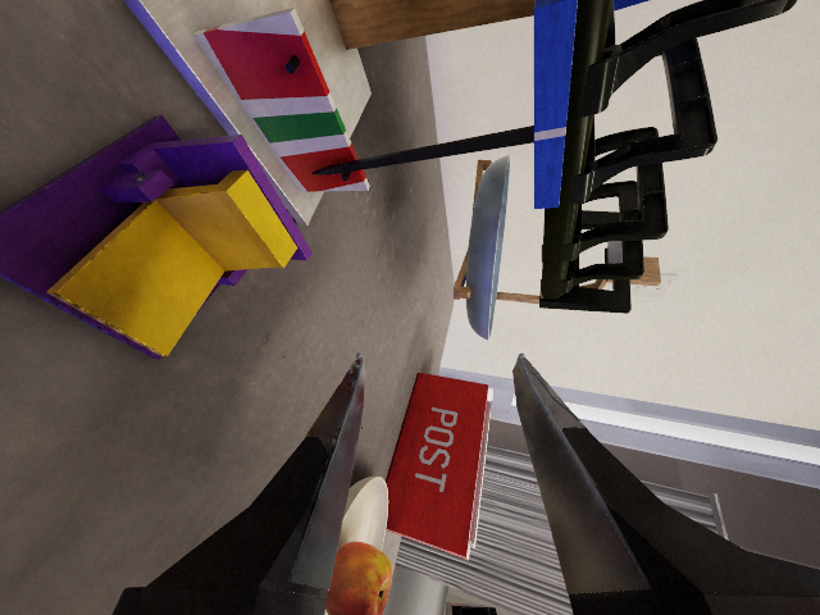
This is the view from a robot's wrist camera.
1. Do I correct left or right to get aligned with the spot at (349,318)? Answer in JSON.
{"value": "left"}
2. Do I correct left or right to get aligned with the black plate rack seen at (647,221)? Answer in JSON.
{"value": "right"}
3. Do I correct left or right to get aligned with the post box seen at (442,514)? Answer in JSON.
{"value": "right"}
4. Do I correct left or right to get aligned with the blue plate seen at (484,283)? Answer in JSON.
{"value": "right"}
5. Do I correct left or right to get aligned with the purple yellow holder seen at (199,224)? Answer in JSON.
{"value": "left"}
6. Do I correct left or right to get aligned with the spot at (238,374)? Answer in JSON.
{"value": "left"}
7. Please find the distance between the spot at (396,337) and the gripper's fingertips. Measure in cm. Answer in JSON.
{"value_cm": 34.4}
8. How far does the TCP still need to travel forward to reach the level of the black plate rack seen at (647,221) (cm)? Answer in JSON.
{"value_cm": 11.3}
